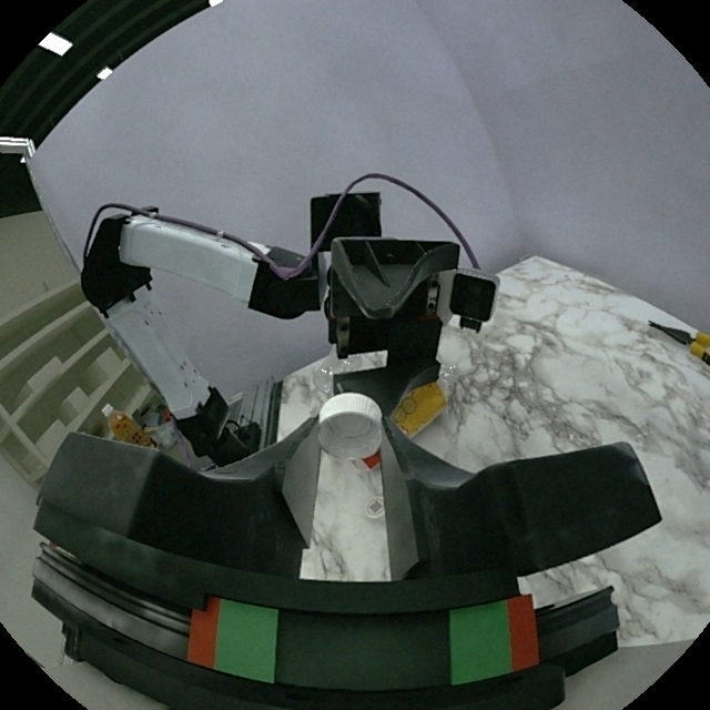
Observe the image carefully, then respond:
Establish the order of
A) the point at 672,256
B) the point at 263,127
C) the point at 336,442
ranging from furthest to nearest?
the point at 263,127
the point at 672,256
the point at 336,442

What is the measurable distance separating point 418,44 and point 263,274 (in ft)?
2.250

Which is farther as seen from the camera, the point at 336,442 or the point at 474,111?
the point at 474,111

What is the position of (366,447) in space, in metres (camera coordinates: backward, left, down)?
(-0.142, -0.006, 0.044)

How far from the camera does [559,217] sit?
0.507 m

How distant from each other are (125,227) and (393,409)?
341mm

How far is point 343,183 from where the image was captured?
0.580 m

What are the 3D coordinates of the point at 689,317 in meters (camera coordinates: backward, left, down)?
(-0.276, -0.537, -0.060)

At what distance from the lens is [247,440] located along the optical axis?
539 mm

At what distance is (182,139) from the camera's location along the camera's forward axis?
18.51 inches

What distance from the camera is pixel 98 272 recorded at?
0.883ft

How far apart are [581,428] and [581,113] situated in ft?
1.607

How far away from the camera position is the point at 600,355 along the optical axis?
0.339 metres

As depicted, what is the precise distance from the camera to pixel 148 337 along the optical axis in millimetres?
341

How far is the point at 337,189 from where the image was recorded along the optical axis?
584 mm

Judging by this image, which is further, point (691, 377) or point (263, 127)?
point (263, 127)

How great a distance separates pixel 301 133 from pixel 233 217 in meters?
0.232
